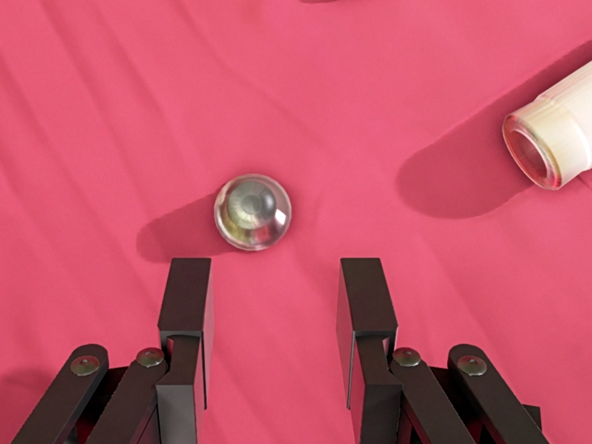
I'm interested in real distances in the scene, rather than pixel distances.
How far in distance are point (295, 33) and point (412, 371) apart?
0.112 meters

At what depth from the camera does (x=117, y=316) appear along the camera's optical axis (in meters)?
0.197

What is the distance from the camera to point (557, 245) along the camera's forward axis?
0.203 metres

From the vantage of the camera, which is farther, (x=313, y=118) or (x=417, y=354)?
(x=313, y=118)

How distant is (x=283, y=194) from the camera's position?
0.653 ft

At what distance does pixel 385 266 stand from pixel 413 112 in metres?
0.041

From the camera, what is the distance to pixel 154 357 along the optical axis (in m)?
0.123

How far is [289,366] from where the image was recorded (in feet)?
0.648

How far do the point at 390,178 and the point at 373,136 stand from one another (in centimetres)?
1.2

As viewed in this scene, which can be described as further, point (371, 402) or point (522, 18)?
point (522, 18)

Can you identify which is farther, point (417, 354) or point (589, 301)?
point (589, 301)

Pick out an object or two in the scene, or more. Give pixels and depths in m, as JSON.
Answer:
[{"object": "white thread spool", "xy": [550, 134], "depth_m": 0.183}, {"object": "thimble", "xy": [238, 215], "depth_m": 0.183}]

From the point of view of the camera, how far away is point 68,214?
19.9cm

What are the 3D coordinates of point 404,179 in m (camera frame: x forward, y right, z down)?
(0.203, 0.028, -0.011)

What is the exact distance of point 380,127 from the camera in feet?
0.670

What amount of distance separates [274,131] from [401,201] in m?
0.037

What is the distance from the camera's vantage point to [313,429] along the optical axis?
19.6 cm

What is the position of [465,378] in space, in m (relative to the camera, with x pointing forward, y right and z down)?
(0.122, 0.026, 0.024)
